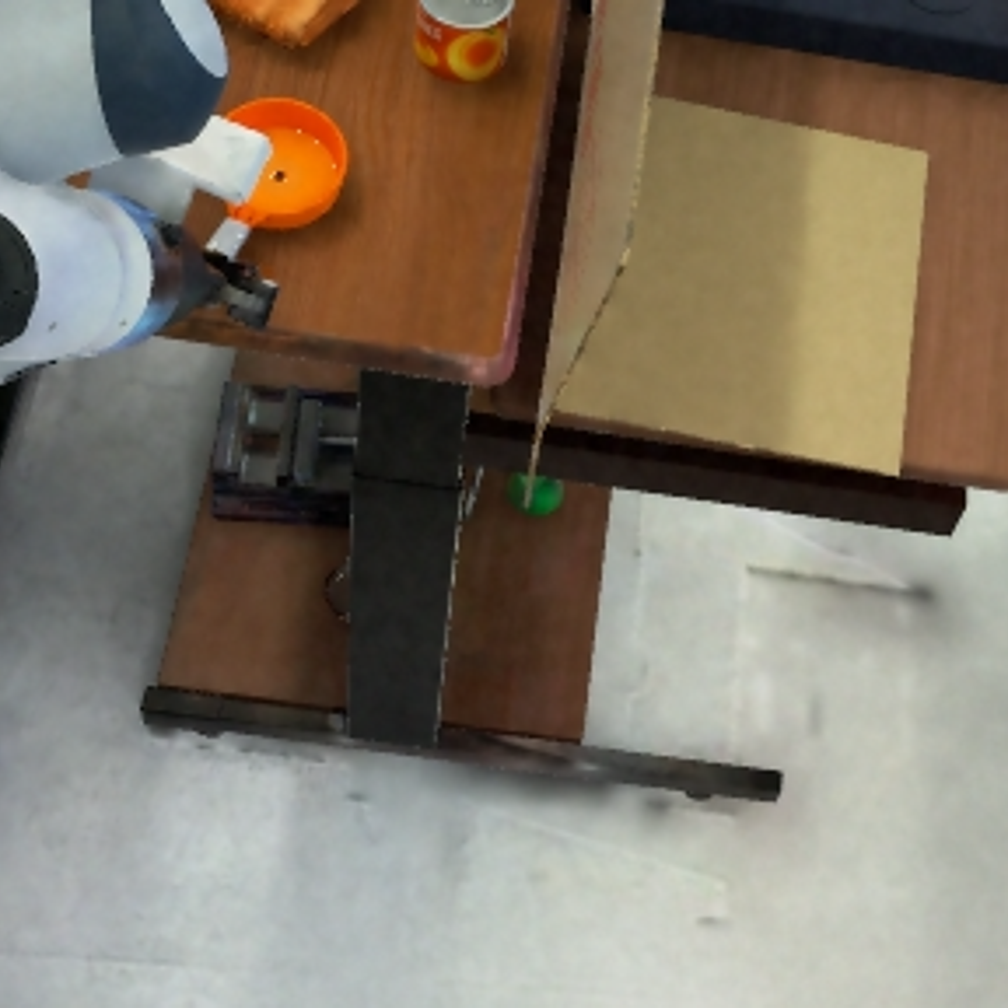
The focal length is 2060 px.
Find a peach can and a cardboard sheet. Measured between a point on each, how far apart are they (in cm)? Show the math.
Peach can: pixel (446, 64), depth ≈ 143.2 cm
Cardboard sheet: pixel (775, 250), depth ≈ 157.7 cm
Difference in the image plane ≈ 25.5 cm
Depth difference = 157.7 - 143.2 = 14.5 cm
Straight-line distance = √(difference in the image plane² + depth difference²) = √(25.5² + 14.5²) = 29.3 cm
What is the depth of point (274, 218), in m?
1.336
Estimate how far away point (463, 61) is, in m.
1.428
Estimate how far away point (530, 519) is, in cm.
208.1
